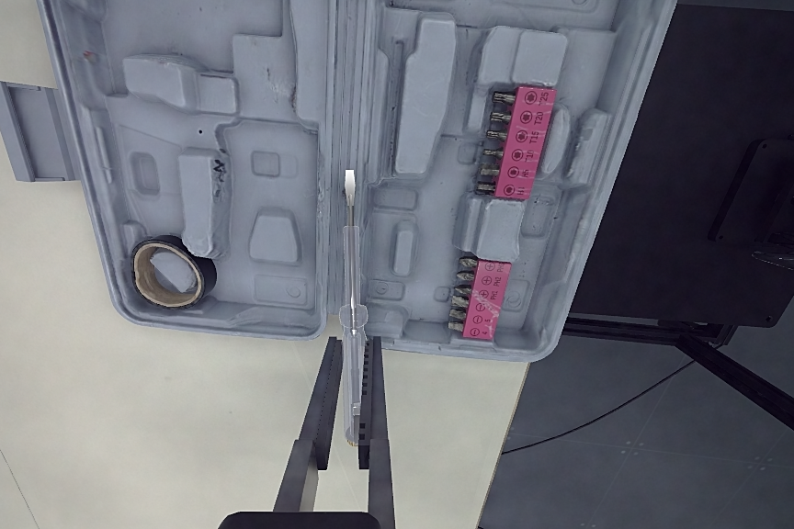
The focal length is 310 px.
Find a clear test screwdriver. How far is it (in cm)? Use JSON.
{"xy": [350, 354], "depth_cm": 14.1}
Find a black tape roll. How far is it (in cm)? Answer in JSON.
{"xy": [146, 287], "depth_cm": 17.8}
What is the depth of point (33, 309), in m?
0.202
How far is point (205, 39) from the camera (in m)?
0.142
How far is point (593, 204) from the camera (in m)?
0.144
